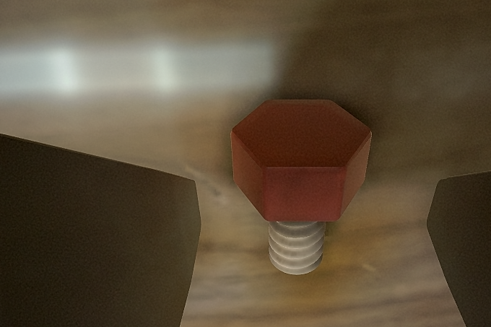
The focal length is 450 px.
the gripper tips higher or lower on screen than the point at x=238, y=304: Higher
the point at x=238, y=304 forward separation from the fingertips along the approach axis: 0.5 cm
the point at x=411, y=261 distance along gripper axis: 0.8 cm
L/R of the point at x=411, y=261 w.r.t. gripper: Right
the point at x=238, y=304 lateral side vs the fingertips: Left
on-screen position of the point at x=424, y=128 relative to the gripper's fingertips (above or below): Above
